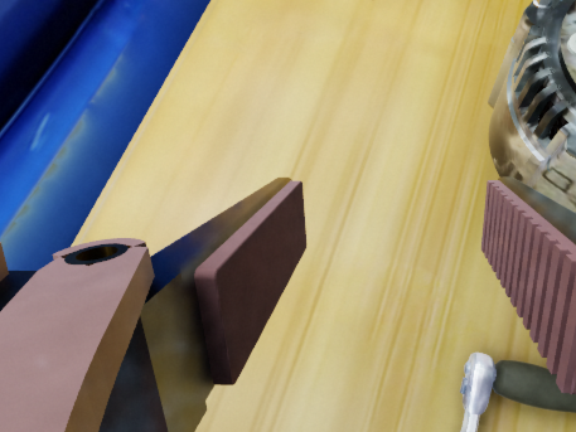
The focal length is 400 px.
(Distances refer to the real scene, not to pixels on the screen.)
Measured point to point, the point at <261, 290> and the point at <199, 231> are 0.6 inches apart.
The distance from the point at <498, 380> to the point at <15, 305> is 10.5 inches.
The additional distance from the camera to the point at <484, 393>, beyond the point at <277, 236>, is 5.5 inches.
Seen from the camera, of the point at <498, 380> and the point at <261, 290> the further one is the point at <498, 380>.
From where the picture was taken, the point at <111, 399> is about 1.9 inches away.
